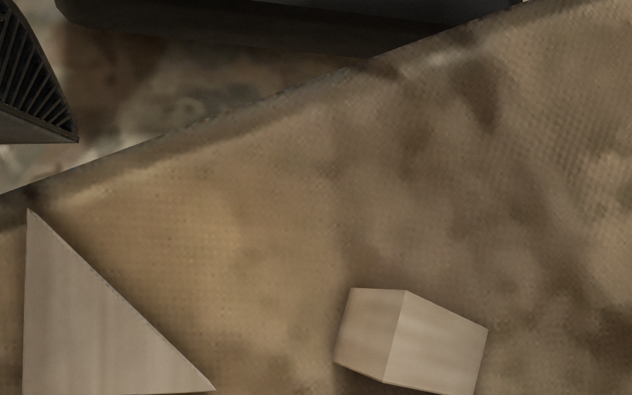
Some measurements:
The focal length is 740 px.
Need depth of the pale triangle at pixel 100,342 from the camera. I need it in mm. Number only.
197
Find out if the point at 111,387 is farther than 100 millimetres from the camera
Yes
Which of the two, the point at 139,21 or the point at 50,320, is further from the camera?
point at 139,21
